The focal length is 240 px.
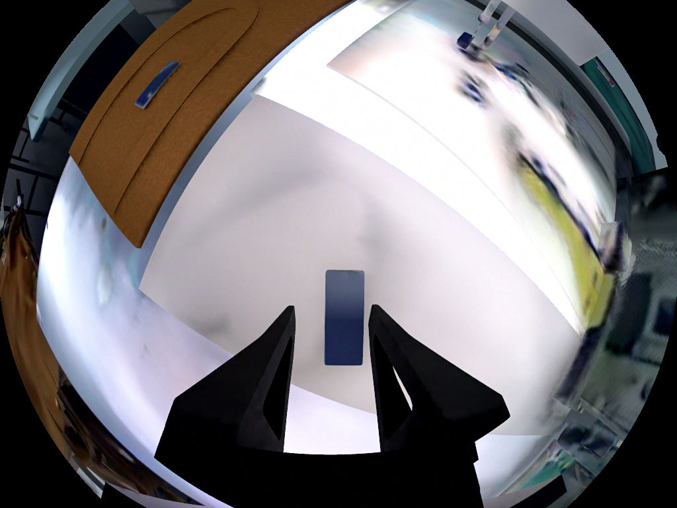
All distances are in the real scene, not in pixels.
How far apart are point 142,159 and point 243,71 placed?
0.368 feet

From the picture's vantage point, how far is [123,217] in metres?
0.138

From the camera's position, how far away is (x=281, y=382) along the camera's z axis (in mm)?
90

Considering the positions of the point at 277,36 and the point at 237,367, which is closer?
the point at 237,367

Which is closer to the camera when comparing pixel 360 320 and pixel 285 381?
pixel 285 381

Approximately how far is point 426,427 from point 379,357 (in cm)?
5.2

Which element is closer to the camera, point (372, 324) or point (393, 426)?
point (393, 426)

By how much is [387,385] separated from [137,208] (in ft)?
0.696

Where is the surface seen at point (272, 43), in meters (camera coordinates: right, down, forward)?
(-0.059, -0.186, 0.143)

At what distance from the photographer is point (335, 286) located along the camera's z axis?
0.433 ft

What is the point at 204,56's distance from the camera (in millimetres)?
139

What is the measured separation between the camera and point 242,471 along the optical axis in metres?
0.029

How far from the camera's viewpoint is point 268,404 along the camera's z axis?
8.3 cm

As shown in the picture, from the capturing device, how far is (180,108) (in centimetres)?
13.9

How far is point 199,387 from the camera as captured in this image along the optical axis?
0.150 feet

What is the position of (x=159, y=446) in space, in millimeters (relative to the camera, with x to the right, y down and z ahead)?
(-39, 42, 28)

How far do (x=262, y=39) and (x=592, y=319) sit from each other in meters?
0.428
